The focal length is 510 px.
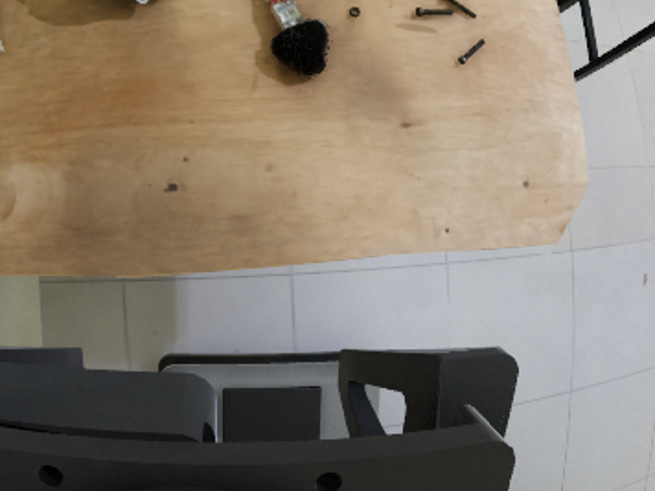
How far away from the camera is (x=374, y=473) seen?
69 millimetres

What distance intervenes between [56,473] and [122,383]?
23 mm

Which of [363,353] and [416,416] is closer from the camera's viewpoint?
[416,416]

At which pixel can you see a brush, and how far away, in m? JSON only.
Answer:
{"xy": [308, 56], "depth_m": 0.422}

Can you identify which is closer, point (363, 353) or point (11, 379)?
point (11, 379)

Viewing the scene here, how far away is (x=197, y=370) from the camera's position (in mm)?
988

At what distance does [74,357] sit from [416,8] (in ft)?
1.498

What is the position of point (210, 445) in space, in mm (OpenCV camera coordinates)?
(-16, 29, 69)

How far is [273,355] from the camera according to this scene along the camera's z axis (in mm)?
1104

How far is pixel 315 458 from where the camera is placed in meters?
0.068

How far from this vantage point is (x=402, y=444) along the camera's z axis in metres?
0.072

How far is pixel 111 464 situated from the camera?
0.201ft

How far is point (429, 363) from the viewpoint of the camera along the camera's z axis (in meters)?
0.105

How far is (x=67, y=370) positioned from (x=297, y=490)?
0.159 feet

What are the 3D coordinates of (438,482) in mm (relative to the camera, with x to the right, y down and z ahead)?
(18, 36, 72)

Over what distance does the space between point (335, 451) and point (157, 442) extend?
0.026m

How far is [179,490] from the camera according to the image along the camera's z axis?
63mm

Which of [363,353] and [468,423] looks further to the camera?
[363,353]
